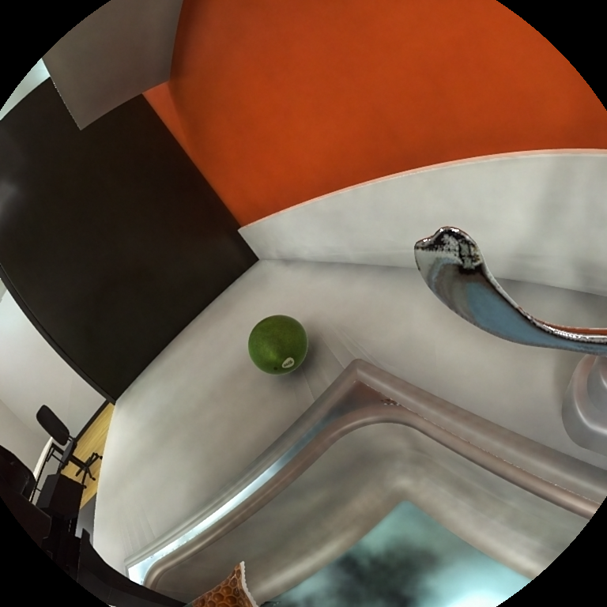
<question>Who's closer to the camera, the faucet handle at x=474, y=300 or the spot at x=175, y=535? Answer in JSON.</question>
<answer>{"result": "faucet handle at x=474, y=300"}</answer>
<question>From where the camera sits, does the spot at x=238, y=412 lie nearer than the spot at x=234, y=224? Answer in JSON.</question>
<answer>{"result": true}</answer>
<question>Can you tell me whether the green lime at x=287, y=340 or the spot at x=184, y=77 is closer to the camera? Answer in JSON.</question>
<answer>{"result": "green lime at x=287, y=340"}</answer>
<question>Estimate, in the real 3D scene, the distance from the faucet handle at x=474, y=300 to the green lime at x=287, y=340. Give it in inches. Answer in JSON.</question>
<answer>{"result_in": 6.3}</answer>
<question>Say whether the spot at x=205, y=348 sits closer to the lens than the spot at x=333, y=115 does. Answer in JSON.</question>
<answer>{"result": false}</answer>
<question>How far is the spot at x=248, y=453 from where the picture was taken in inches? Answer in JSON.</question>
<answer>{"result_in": 7.3}</answer>
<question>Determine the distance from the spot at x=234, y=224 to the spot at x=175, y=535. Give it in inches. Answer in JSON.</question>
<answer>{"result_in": 25.9}</answer>
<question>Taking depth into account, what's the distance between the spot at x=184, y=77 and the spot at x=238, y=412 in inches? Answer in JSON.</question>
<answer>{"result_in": 20.6}</answer>
